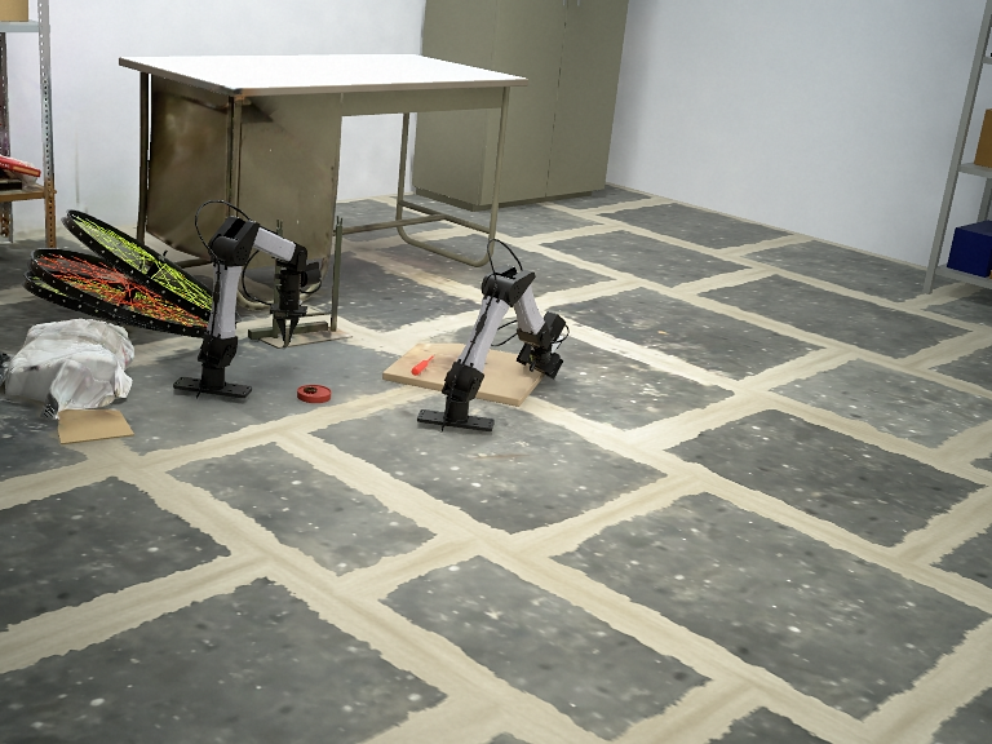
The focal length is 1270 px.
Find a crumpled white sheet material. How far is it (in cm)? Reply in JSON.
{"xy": [51, 355], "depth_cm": 325.2}
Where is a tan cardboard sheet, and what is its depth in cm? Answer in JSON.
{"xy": [74, 432], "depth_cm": 308.1}
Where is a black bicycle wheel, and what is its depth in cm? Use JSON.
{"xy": [109, 229], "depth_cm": 386.8}
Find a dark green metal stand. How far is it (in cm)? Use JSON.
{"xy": [317, 333], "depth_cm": 394.1}
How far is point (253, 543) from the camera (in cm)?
265.7
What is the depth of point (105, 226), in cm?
385.5
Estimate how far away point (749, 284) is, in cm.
504.3
